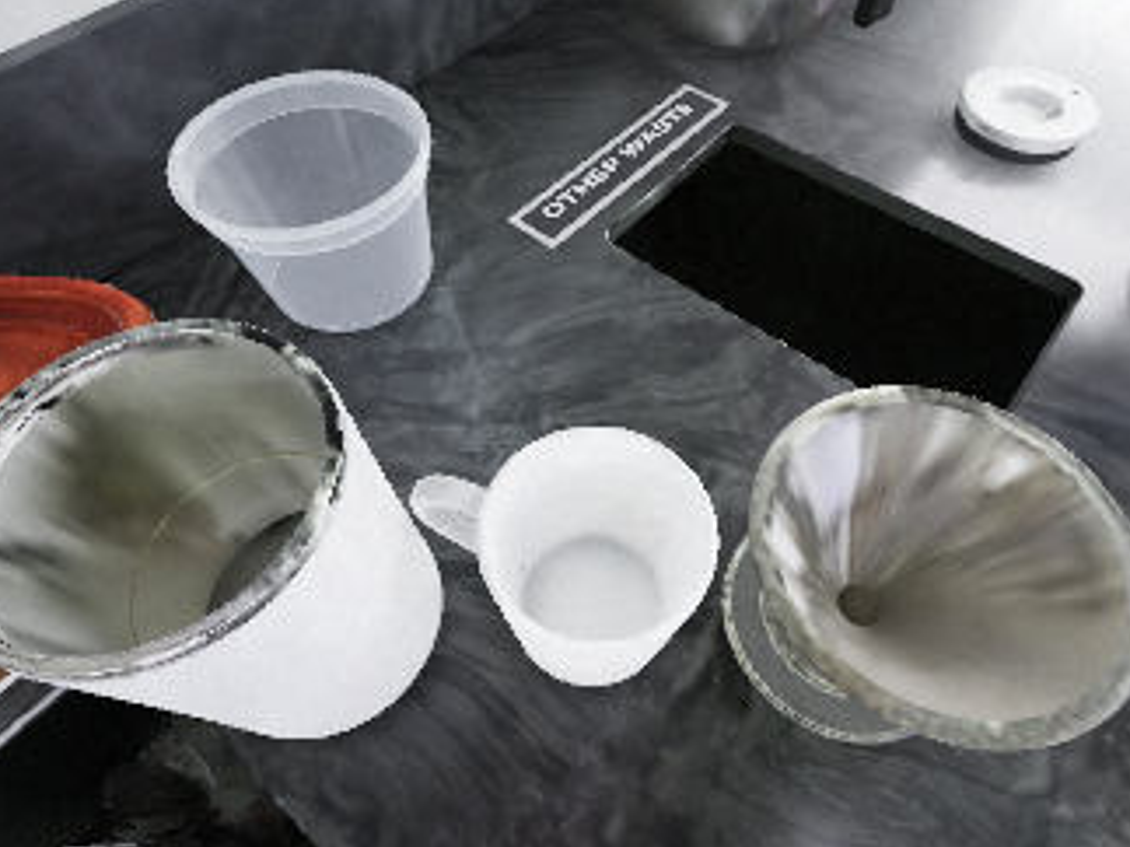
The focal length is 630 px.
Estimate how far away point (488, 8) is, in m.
0.449
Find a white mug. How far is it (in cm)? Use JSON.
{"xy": [613, 551], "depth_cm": 26.5}
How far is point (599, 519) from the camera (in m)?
0.254
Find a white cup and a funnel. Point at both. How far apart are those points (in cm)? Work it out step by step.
White cup: at (99, 523), depth: about 18.8 cm
Funnel: at (1044, 635), depth: about 18.6 cm
Difference in the image plane: about 28.5 cm
Depth difference = 18.8 - 18.6 = 0.2 cm
Total distance = sqrt(difference in the image plane^2 + depth difference^2) = sqrt(28.5^2 + 0.2^2) = 28.5 cm
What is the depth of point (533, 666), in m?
0.248
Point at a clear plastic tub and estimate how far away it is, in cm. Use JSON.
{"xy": [330, 173], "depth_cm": 34.9}
